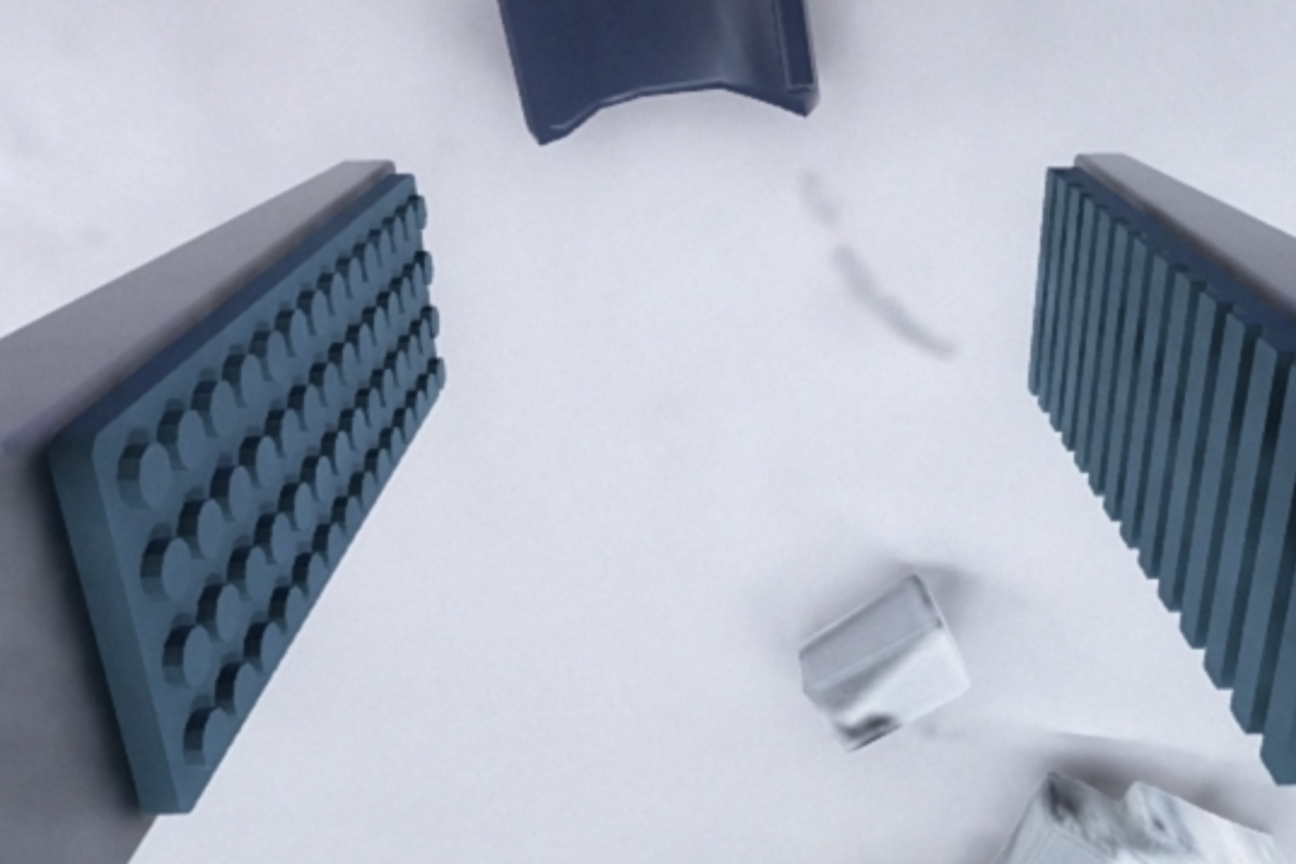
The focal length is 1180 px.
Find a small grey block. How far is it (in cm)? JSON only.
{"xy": [911, 679], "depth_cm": 16.3}
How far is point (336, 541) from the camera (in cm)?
8.2
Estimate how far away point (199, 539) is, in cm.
6.1
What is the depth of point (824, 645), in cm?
17.1
